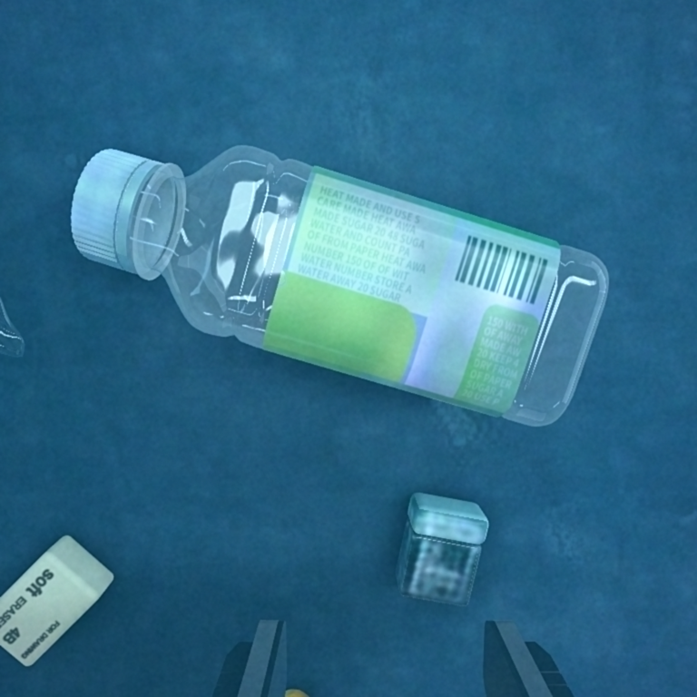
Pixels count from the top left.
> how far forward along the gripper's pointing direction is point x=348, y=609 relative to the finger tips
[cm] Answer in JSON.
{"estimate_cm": 6.7}
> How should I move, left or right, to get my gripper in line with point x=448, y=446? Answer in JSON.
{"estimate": "right"}
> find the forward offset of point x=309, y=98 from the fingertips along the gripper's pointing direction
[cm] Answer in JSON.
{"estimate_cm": 6.6}
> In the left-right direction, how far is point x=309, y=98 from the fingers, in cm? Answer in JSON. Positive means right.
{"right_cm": -2.5}
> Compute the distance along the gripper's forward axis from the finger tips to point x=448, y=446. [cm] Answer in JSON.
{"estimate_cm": 6.8}
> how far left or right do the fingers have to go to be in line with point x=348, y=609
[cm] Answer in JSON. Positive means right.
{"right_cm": -1.0}
